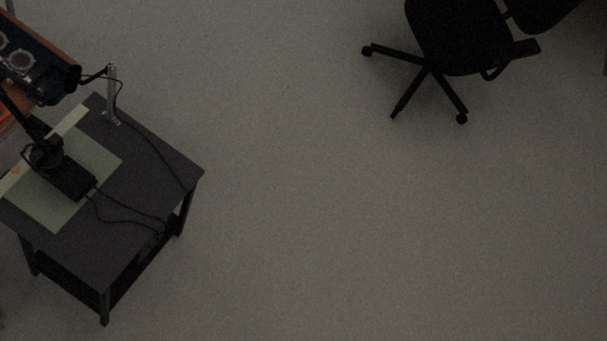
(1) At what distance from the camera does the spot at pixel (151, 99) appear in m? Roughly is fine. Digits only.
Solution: 3.2
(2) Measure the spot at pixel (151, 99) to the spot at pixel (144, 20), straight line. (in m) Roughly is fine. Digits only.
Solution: 0.4
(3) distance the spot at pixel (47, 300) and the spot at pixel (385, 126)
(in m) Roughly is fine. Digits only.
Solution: 1.7
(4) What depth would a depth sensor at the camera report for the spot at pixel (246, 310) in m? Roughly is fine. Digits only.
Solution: 2.9
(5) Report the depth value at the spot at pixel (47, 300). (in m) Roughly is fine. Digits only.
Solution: 2.8
